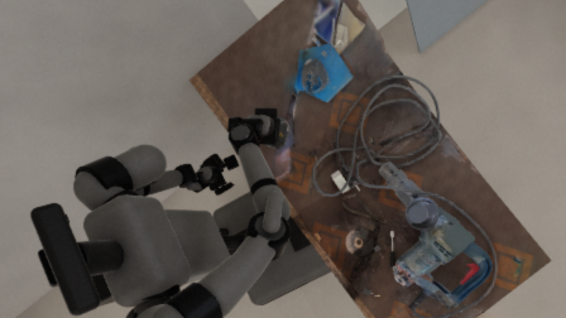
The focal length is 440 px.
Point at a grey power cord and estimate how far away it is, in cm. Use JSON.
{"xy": [353, 182], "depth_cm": 127.9}
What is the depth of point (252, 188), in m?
0.971
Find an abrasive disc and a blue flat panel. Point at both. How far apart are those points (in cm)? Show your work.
Abrasive disc: at (353, 245), depth ≈ 129.8 cm
Blue flat panel: at (336, 70), depth ≈ 132.6 cm
Difference in the image plane ≈ 53.4 cm
Depth difference = 132.6 - 129.8 = 2.8 cm
Distance = sqrt(difference in the image plane^2 + depth difference^2) = sqrt(53.4^2 + 2.8^2) = 53.5 cm
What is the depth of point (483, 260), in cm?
116.0
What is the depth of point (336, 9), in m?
1.324
